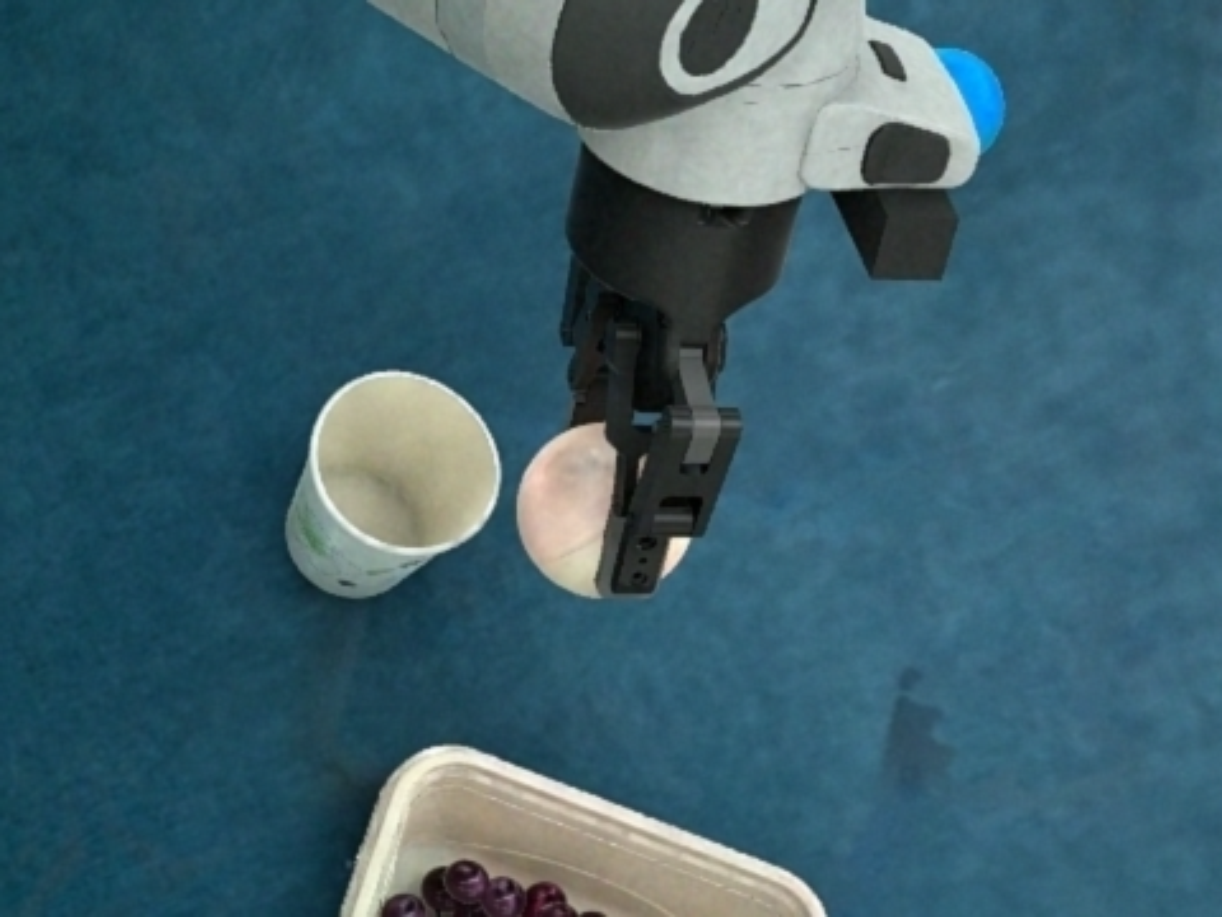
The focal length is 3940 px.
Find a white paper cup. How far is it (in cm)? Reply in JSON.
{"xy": [439, 477], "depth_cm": 152.7}
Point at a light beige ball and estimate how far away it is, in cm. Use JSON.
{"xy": [579, 469], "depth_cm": 135.8}
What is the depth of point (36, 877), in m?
1.451
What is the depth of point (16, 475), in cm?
150.3
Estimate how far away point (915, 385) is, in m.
1.660
